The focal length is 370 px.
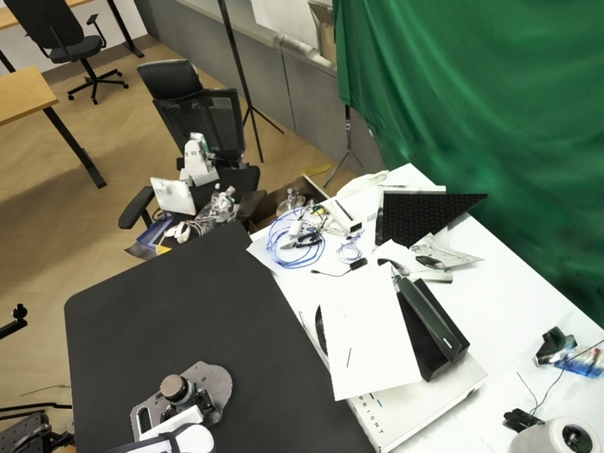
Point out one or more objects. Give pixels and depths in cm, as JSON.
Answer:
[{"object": "white flat panel", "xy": [369, 335], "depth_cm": 92.3}, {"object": "dark elongated box", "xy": [442, 339], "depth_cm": 83.3}, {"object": "black keyboard", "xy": [408, 221], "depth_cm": 133.6}]

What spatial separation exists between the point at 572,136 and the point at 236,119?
1.439 m

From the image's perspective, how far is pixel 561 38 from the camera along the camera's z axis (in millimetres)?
892

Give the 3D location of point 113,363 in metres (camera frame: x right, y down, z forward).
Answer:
(-0.589, 0.430, 1.174)

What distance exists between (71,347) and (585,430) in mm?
1410

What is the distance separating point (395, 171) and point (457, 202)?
346 millimetres

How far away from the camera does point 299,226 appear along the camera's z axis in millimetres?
1425

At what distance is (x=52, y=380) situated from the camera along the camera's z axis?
77.39 inches

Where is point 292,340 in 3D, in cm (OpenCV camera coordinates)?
(-2.8, 35.3, 113.6)

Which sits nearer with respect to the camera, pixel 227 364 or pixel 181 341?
pixel 227 364

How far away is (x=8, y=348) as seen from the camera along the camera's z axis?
2.133 metres

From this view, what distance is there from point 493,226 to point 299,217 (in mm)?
768

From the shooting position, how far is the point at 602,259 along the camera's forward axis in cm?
103.7

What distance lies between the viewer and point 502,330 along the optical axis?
1083mm

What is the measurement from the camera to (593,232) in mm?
1027

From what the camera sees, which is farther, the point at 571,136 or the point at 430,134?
the point at 430,134

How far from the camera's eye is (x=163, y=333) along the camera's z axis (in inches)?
47.90

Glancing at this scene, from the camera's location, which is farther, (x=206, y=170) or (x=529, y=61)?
(x=206, y=170)
